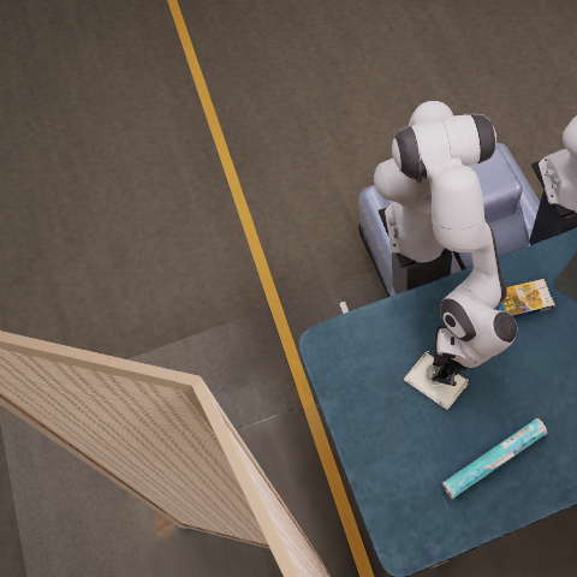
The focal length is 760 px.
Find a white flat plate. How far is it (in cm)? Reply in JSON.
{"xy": [448, 393], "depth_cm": 199.7}
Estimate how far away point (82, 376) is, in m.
1.117
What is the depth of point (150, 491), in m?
2.011
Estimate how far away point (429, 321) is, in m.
2.098
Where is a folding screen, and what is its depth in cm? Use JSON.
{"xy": [202, 476], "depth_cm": 162.3}
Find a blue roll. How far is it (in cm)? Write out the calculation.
Location: (459, 481)
Edges: (446, 492), (543, 424)
Size in pixels = √((543 - 446)² + (492 - 424)²) = 118 px
Actual size ≈ 30.1 cm
Distance = focal length · actual size / size in pixels = 760 · 30.1 / 118 = 193.9 cm
